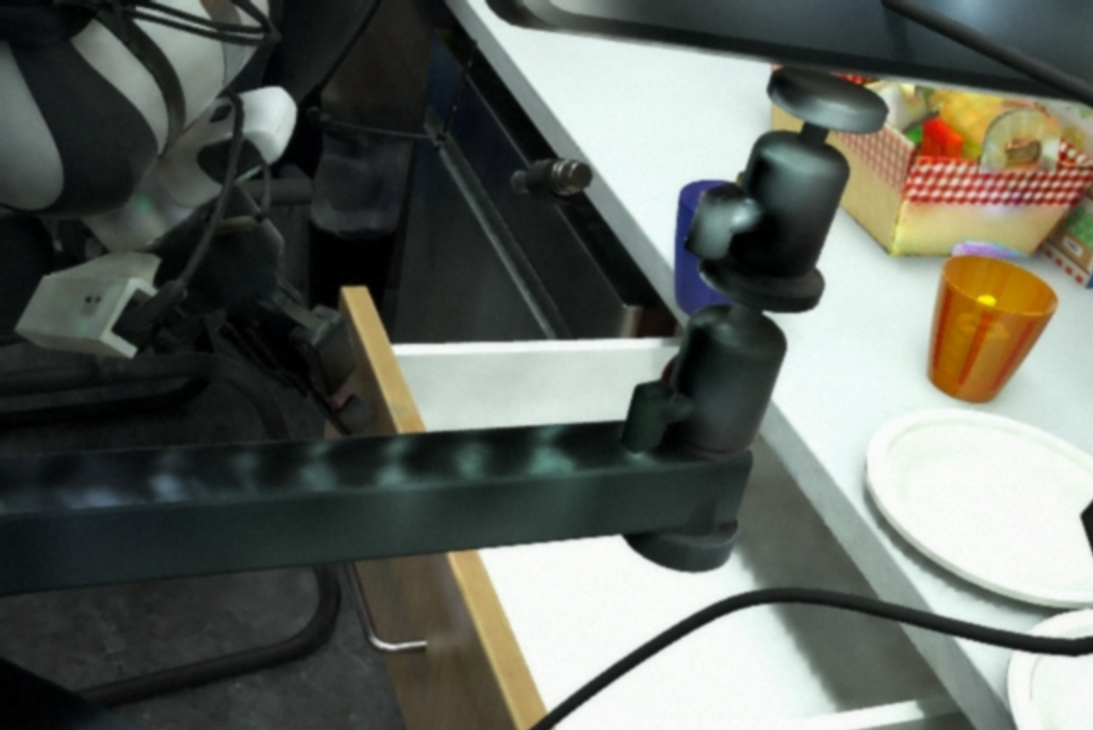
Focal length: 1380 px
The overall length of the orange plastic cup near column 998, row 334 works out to 10.2 centimeters.
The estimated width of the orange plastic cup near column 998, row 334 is 7.0 centimeters.
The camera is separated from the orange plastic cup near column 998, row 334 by 88.9 centimeters.
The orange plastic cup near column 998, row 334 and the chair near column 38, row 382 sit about 101.1 centimeters from each other.
